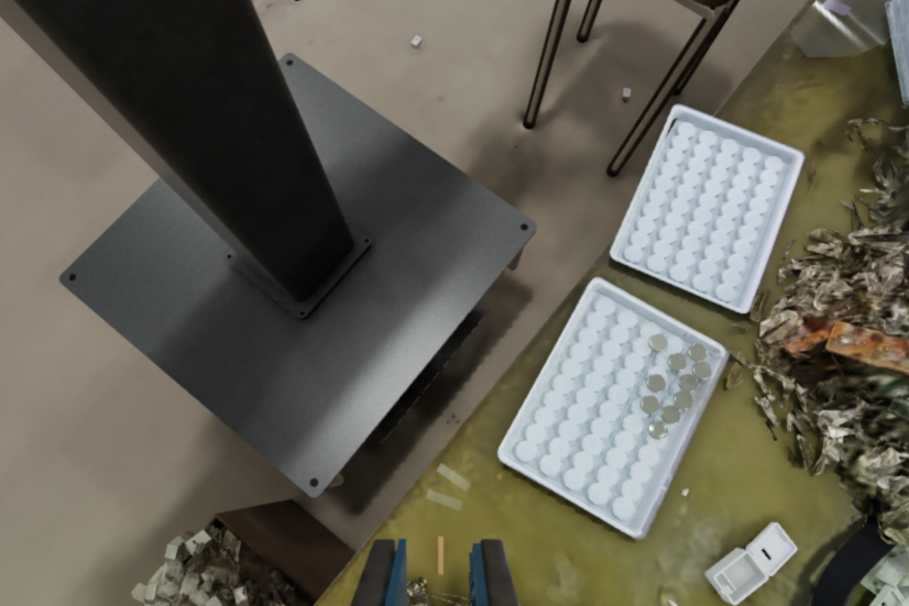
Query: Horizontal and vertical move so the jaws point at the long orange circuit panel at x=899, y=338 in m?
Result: right 0.24 m, up 0.06 m
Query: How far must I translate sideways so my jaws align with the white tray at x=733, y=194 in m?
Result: right 0.20 m
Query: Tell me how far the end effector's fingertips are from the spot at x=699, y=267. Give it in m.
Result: 0.28 m
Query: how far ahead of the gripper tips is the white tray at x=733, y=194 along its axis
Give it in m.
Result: 0.21 m
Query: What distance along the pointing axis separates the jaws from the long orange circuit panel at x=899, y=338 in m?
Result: 0.13 m
